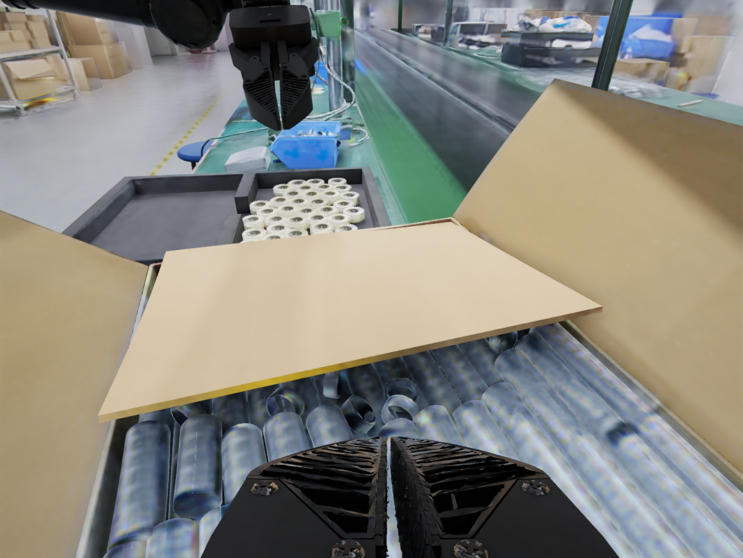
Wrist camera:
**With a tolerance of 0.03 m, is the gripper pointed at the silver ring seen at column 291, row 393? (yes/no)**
No.

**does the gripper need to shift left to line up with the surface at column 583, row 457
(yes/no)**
No.

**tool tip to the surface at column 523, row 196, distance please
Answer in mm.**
Roughly 231 mm.

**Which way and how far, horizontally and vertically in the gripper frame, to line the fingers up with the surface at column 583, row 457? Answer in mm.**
Right by 85 mm and down by 20 mm.

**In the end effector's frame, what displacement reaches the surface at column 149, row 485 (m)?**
Left by 0.092 m, down by 0.026 m and forward by 0.036 m.

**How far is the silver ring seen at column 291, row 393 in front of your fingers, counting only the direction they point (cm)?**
Roughly 7.5 cm.

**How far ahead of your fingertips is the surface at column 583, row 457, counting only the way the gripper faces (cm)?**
Roughly 5.1 cm.

